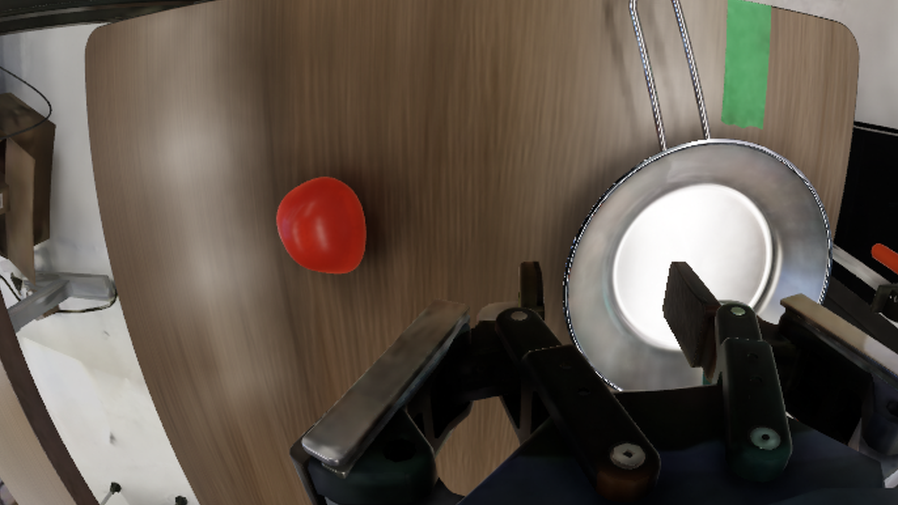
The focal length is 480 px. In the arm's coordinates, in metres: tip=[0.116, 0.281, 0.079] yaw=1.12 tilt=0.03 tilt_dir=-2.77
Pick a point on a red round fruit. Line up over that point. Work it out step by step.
Red round fruit: at (327, 223)
Spot straight below the gripper: (590, 244)
Gap right in the picture ≈ -0.112 m
Gap up in the picture ≈ 0.014 m
Picture right, in the arm's axes = (cos(yaw), sin(yaw)) = (cos(1.12), sin(1.12)) = (0.436, 0.900)
Picture up, in the arm's axes = (-sin(yaw), cos(yaw)) = (-0.900, 0.436)
Move = gap right · picture right + gap up · picture up = -0.112 · (0.436, 0.900) + 0.014 · (-0.900, 0.436) = (-0.061, -0.095) m
Target = tip + move = (0.116, 0.281) + (-0.061, -0.095) = (0.055, 0.186) m
Distance to move = √((-0.061)² + (-0.095)²) = 0.113 m
Lined up already (within 0.02 m)? 0.113 ≥ 0.02, so no
